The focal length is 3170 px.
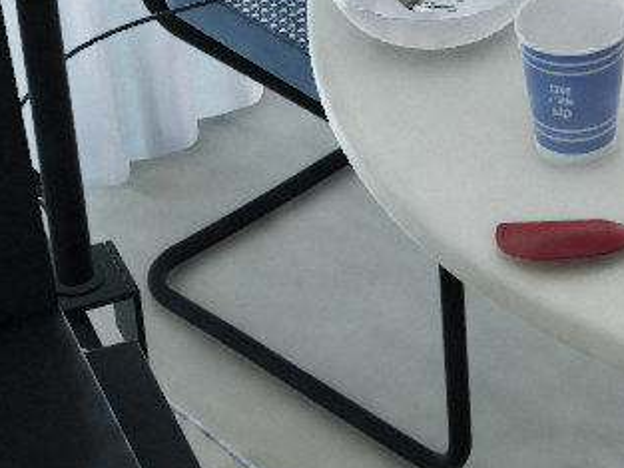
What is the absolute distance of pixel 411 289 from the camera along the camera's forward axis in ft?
11.664

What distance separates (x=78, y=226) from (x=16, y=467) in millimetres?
358

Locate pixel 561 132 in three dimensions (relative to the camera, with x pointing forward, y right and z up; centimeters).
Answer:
(238.2, 18.7, 7.7)

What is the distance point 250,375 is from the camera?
3.455 metres

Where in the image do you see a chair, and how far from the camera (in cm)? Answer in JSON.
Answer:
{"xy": [164, 291], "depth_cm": 354.8}

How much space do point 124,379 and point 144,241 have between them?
1573mm

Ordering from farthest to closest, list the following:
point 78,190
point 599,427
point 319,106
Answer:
point 599,427, point 319,106, point 78,190

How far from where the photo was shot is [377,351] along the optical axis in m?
3.472

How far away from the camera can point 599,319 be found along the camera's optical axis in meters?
2.257

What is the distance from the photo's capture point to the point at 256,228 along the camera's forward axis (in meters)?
3.671

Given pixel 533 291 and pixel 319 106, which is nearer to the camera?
pixel 533 291

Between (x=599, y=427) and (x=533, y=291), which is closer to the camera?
(x=533, y=291)

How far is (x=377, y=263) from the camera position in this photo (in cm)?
359.8

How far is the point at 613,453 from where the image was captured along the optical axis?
3.306m

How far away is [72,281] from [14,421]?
32.6cm

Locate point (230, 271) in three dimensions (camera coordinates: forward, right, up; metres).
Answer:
(3.607, -0.092, -0.043)

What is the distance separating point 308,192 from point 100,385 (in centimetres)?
163.9

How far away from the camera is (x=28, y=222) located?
2.060m
